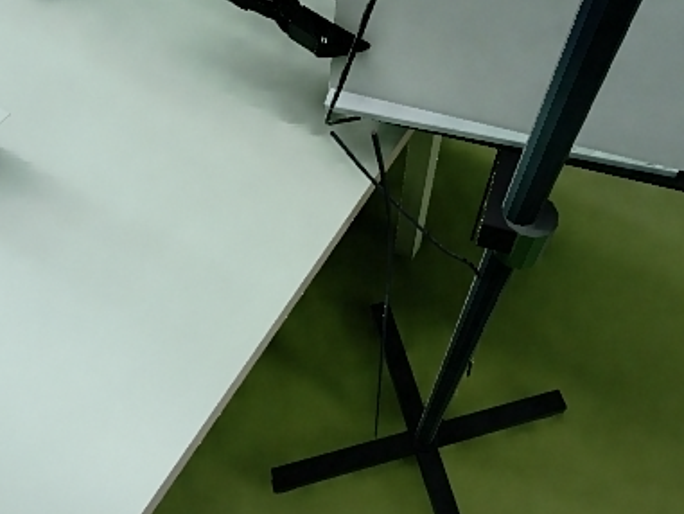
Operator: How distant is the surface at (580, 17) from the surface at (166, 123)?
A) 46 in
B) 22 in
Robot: B
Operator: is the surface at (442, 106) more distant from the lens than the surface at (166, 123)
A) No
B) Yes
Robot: A
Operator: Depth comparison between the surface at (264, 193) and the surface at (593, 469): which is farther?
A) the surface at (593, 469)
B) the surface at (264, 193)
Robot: A
